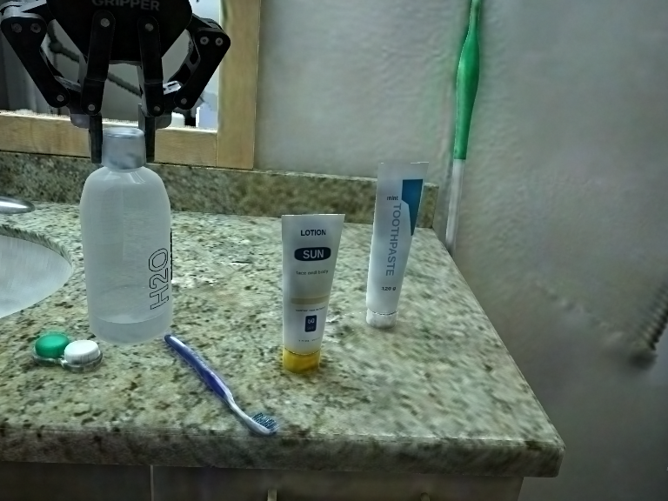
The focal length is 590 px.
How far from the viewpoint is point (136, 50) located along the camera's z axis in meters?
0.372

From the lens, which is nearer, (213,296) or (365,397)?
(365,397)

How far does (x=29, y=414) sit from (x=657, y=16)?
1013mm

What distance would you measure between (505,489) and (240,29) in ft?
2.336

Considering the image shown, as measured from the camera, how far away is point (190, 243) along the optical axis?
86.2cm

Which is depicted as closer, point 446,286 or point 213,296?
point 213,296

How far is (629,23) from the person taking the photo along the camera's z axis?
928 mm

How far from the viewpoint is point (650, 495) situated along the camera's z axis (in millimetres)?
1321

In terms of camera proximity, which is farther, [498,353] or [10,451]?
[498,353]

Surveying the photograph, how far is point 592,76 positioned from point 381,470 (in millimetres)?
750

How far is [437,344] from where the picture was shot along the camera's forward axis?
2.175ft

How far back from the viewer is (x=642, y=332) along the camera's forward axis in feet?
3.782

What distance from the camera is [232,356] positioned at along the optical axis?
60.3cm

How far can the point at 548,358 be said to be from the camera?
1165 mm

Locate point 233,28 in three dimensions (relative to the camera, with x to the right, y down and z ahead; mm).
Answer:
(-150, -332, 880)

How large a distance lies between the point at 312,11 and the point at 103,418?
2.181ft

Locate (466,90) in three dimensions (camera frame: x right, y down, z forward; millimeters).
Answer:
(204, -247, 906)
